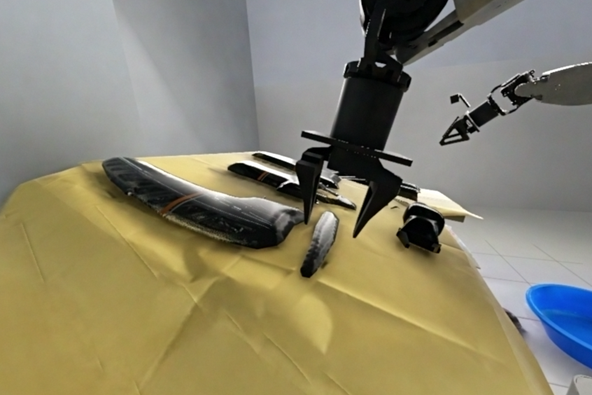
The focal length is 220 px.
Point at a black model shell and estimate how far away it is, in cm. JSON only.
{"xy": [422, 232], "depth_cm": 30.7}
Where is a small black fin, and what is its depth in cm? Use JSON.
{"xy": [308, 267], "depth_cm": 20.7}
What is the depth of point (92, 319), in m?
0.149
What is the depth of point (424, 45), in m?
0.172
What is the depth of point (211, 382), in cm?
12.6
